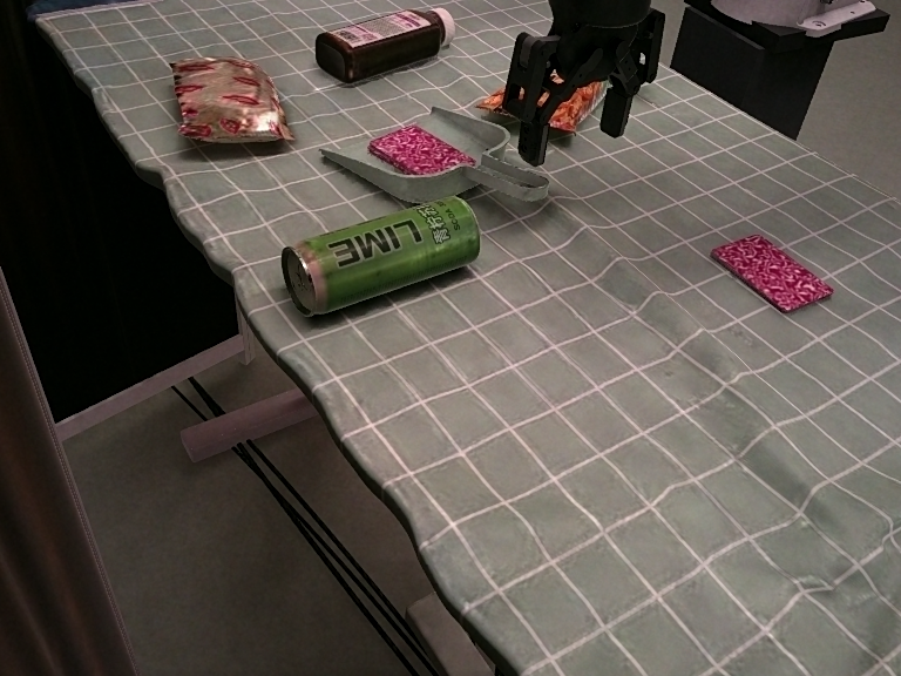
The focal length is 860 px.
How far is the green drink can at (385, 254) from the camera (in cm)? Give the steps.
Real span ≈ 15.1 cm
Edge pixels: (286, 284), (479, 227)
Span in the image = √((479 − 286)² + (284 − 227)²) = 201 px
Depth = focal length × real span / span in the image = 860 × 15.1 / 201 = 64.6 cm
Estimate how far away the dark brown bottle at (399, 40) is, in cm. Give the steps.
Real span ≈ 14.8 cm
Edge pixels: (317, 63), (444, 28)
Span in the image = √((444 − 317)² + (63 − 28)²) = 132 px
Depth = focal length × real span / span in the image = 860 × 14.8 / 132 = 96.4 cm
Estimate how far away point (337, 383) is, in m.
0.583
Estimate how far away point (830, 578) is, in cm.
50.0
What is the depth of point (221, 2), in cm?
104.0
